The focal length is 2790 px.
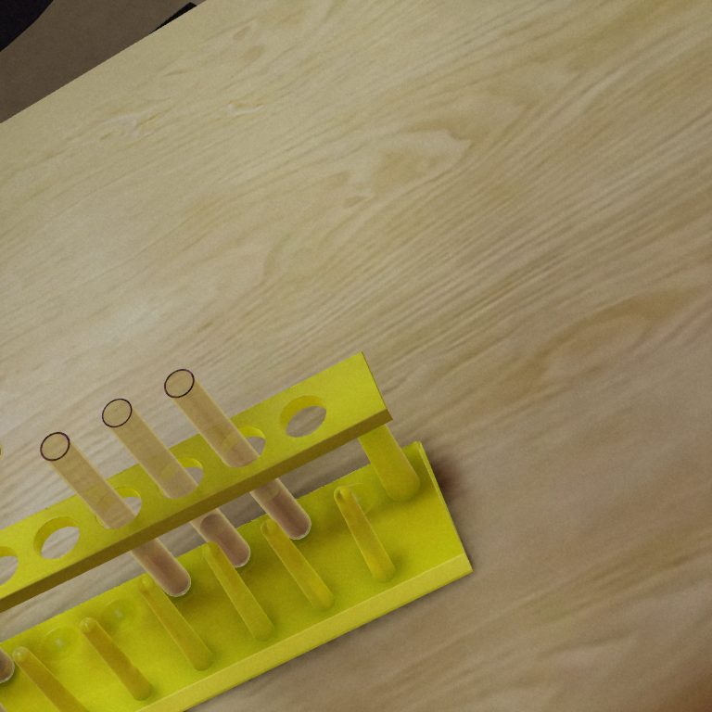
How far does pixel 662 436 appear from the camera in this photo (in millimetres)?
1323

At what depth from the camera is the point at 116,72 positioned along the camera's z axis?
160.6 centimetres

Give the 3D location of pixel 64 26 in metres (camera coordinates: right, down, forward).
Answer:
(-0.293, -0.331, 2.800)

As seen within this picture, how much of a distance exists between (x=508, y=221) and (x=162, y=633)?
28.3cm

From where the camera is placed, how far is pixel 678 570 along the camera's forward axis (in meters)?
1.275

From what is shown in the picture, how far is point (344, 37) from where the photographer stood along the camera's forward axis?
155.9 cm

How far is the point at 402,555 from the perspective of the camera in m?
1.320

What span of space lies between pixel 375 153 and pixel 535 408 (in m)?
0.208

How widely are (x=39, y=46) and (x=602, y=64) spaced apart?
4.581 feet

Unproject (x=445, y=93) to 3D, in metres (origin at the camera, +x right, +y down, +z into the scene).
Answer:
(0.048, -0.142, 1.507)

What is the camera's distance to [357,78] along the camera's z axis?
60.49 inches

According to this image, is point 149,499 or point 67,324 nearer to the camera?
point 149,499

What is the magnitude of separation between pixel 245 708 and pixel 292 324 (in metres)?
0.227

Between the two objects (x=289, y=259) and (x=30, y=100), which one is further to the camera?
(x=30, y=100)

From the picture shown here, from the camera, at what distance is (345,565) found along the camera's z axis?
52.27 inches

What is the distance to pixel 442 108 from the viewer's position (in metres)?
1.501

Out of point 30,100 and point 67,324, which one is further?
point 30,100
